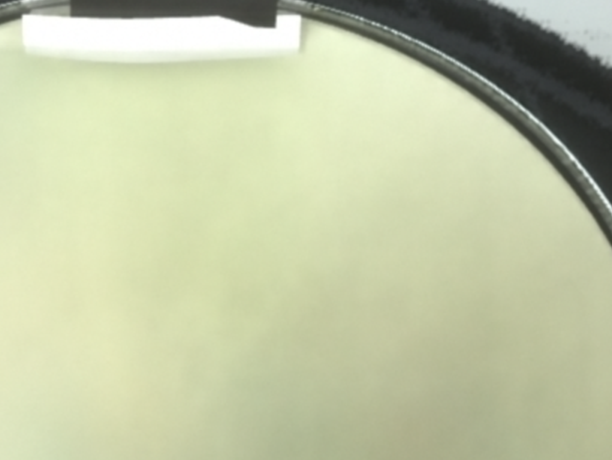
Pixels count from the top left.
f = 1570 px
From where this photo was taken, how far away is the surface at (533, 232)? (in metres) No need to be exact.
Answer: ~0.15 metres
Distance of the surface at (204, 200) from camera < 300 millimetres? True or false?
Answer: true
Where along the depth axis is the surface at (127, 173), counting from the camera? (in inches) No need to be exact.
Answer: ~6 inches
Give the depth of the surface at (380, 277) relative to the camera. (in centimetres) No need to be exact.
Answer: ~15 centimetres
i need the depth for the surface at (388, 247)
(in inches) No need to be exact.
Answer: ~6 inches
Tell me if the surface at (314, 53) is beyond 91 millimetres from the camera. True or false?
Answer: true
